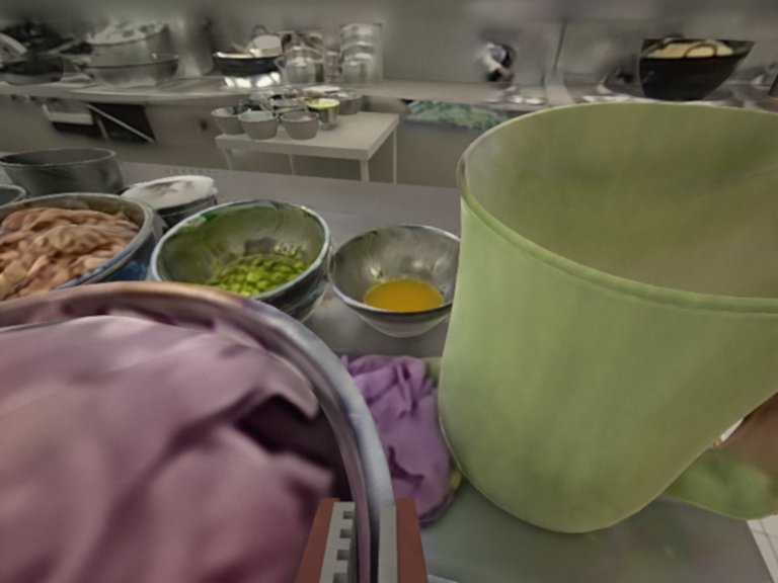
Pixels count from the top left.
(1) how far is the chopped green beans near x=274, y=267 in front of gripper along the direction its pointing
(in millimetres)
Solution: roughly 309 mm
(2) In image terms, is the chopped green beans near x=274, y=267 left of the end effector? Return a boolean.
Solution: true
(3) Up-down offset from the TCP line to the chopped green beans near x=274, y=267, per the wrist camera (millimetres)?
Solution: up 8 mm
